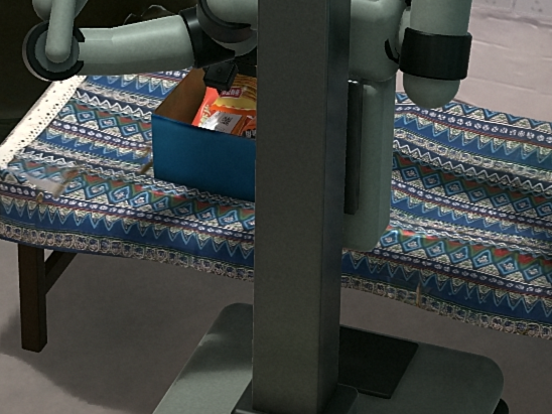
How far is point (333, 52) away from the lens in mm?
3827

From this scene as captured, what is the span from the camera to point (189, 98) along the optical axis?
15.040ft

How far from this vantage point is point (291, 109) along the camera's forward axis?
386.6cm

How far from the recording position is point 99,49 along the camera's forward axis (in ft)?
13.351

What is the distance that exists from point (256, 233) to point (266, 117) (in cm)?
19.3

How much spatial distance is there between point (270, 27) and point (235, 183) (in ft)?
2.225

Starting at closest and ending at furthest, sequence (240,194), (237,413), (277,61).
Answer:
(277,61), (237,413), (240,194)

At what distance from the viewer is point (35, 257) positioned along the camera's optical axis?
4650 millimetres

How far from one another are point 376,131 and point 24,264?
0.877 meters

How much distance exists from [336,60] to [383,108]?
0.580ft

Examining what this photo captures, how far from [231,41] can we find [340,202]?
0.910 feet

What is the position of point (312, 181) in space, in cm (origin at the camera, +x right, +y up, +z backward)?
(5.0, 3.5, -391.6)

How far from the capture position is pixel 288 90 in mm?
3851

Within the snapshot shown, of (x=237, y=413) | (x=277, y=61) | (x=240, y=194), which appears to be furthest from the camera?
(x=240, y=194)

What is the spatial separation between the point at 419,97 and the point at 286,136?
0.635ft

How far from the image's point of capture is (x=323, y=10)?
3.766 metres

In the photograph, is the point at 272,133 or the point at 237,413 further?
the point at 237,413

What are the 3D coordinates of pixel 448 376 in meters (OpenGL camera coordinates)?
(0.265, -0.260, -4.384)

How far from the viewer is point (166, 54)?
4086 mm

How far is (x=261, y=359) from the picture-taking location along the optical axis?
4.109 metres

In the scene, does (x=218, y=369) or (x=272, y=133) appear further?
(x=218, y=369)

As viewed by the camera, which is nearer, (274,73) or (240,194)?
(274,73)

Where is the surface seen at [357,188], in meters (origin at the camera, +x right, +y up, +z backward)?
(0.115, 0.026, -4.051)
